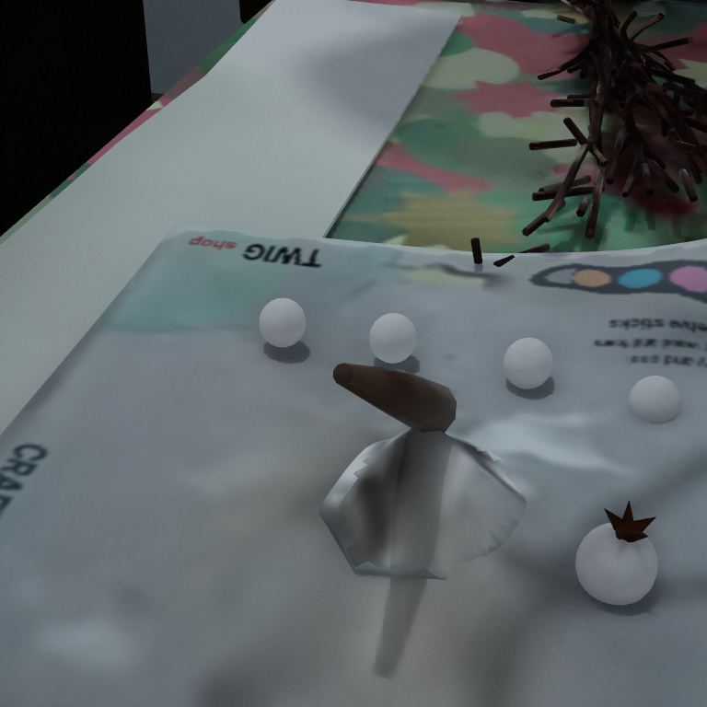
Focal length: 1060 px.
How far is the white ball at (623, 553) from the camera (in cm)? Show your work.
Real span ~ 1.4 cm
Endpoints: (595, 598), (645, 518)
Apparent span = sqrt((645 - 595)**2 + (598 - 518)**2) = 94 px
Distance from the camera = focal length * real span / apparent span = 1060 * 1.4 / 94 = 15.8 cm
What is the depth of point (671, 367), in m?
0.210
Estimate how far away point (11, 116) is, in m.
0.651
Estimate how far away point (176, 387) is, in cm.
20.8
